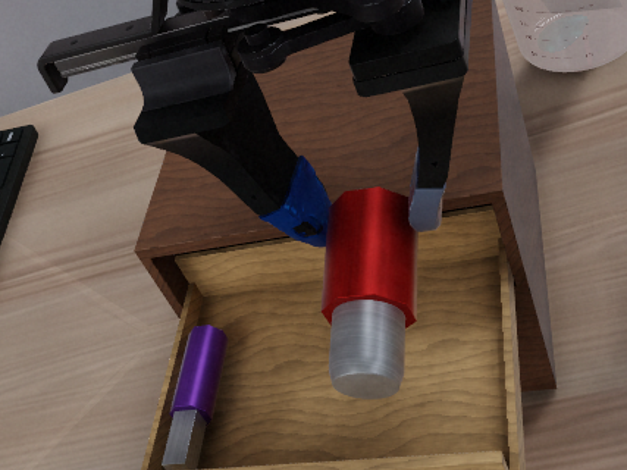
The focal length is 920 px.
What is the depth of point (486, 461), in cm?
26.4
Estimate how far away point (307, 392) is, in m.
0.359
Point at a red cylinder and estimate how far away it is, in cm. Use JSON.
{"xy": [376, 276], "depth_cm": 28.0}
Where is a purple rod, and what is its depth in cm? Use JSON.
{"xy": [200, 395], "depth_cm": 36.1}
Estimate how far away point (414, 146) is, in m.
0.364
